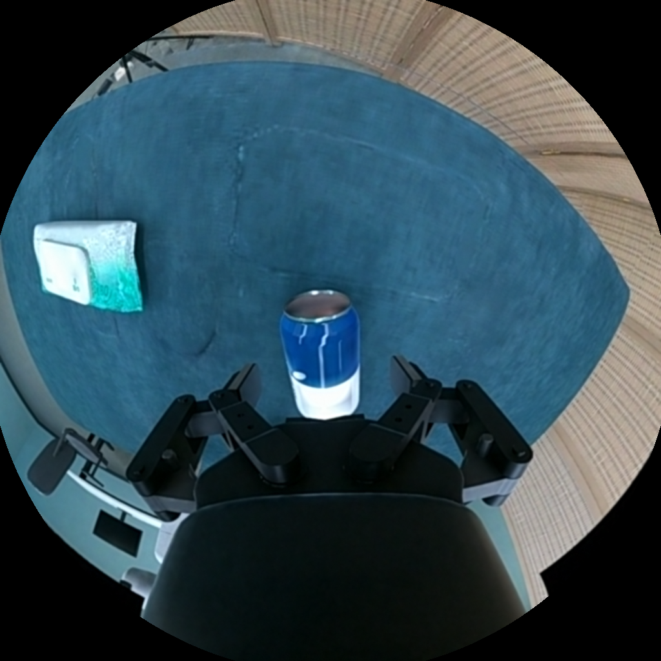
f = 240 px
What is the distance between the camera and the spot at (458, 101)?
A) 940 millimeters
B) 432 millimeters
B
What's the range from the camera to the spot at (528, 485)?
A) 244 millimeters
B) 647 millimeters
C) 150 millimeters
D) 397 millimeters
B
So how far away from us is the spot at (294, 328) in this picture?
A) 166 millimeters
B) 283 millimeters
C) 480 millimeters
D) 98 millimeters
A
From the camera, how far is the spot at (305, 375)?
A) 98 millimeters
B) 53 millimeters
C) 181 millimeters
C
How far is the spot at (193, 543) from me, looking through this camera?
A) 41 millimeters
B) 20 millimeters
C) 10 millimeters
B
